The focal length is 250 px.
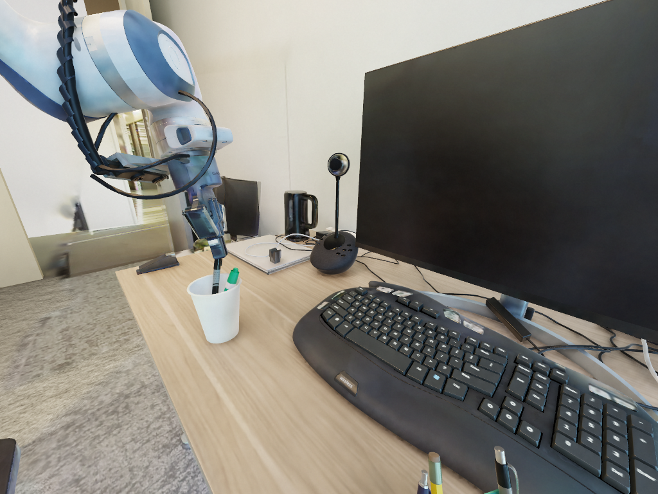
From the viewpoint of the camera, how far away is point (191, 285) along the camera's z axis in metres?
0.440

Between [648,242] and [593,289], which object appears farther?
[593,289]

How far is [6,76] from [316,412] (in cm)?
52.6

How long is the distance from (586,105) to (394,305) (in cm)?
41.1

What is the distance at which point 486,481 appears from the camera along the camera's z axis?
24.9 cm

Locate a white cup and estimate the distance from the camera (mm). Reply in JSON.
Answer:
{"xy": [211, 308], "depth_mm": 417}

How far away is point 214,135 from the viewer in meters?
0.320

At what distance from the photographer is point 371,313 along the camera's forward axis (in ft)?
1.527

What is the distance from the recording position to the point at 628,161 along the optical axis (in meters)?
0.316

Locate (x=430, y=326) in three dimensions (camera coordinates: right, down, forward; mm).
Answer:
(177, 138, 426)

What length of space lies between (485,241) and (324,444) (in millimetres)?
415

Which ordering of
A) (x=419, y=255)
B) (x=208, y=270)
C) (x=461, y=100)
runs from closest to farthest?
(x=461, y=100) → (x=419, y=255) → (x=208, y=270)

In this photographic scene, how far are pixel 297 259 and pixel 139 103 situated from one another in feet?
1.802

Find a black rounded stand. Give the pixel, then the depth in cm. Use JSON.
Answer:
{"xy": [330, 255], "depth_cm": 71.1}

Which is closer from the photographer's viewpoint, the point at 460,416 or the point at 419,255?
the point at 460,416

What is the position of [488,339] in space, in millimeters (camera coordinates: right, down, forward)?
(264, 153, 407)

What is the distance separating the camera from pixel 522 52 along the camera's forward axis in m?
0.366

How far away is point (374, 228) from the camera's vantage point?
2.071ft

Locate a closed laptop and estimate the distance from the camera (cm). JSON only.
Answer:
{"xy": [290, 258], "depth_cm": 79.8}

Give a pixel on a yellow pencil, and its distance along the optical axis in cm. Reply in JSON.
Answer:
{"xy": [437, 483], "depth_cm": 16.3}

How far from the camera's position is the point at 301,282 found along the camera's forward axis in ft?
2.241
